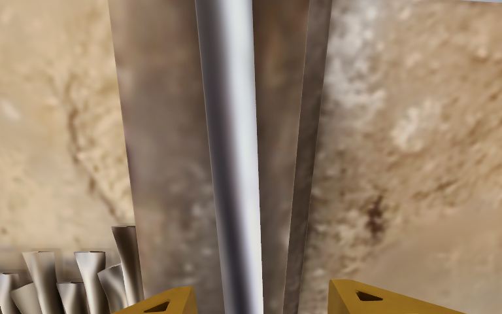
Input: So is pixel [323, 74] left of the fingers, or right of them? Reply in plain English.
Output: To grasp pixel [323, 74], the jaws have to slide right.
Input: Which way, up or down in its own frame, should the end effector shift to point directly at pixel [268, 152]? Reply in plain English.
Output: For pointing at pixel [268, 152], the required vertical shift in the gripper's frame is up.
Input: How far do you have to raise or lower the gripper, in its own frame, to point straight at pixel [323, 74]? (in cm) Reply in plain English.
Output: The up/down move of the end effector in its own frame that lines it up with pixel [323, 74] is 3.4cm up.
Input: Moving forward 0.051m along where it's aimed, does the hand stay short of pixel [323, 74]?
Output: yep
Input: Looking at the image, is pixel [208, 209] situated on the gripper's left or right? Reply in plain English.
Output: In the photo, pixel [208, 209] is found to the left of the gripper.
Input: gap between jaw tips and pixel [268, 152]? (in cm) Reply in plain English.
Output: From the fingertips, the distance to pixel [268, 152] comes to 3.6cm.
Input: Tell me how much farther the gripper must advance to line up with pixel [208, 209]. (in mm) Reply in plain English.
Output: Counting only the direction the gripper points, pixel [208, 209] is ahead of the jaw tips by 16mm.
